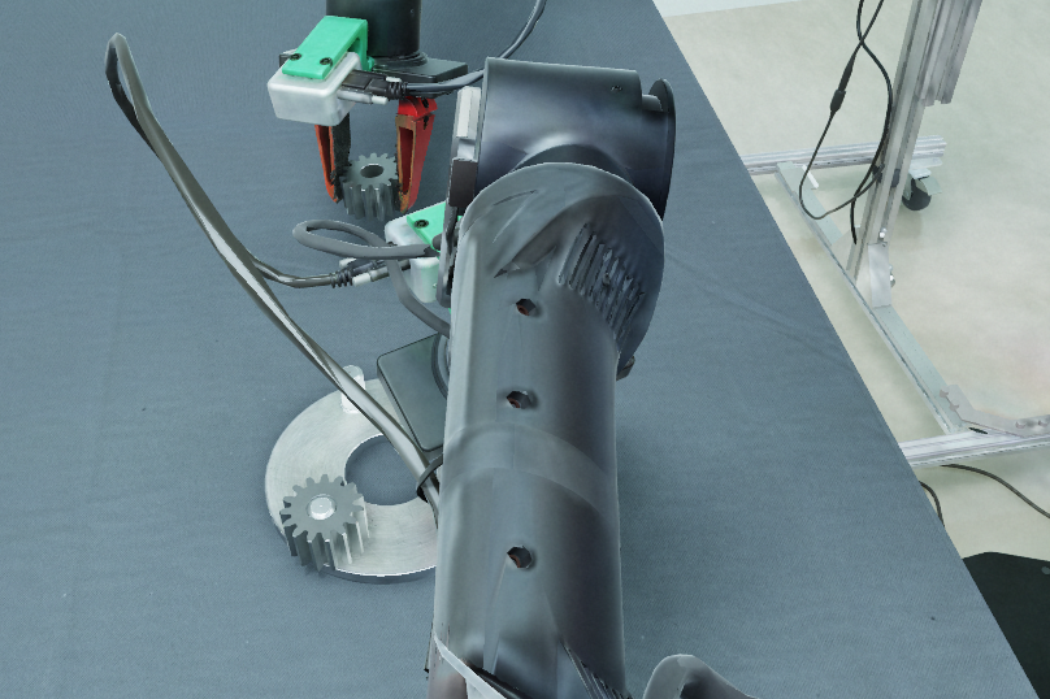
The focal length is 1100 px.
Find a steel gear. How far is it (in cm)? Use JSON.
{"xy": [341, 539], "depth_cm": 54.1}
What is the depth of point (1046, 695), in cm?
108.2
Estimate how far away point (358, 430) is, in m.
0.620
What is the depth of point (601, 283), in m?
0.317
